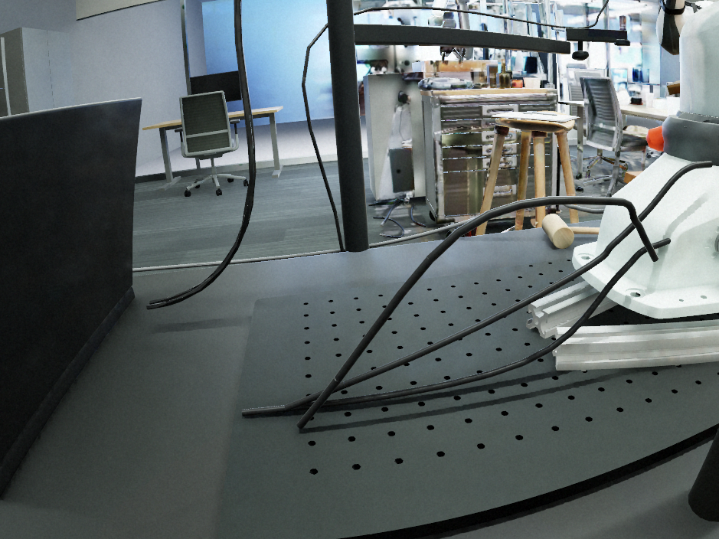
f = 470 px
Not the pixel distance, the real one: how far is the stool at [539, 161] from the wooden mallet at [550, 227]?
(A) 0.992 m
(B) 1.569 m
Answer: A
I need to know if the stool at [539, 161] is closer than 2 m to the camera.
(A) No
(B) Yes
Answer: B
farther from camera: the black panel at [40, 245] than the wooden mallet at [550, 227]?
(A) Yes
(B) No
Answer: B
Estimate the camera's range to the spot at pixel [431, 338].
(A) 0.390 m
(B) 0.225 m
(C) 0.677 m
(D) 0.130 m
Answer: A
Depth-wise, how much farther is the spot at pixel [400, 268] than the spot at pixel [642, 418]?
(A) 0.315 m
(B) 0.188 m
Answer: A
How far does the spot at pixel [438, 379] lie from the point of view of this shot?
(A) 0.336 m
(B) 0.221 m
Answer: A
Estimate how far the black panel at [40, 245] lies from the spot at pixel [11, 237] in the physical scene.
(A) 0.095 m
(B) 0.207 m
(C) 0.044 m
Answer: C
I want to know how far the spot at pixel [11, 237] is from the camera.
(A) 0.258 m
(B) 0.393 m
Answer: A
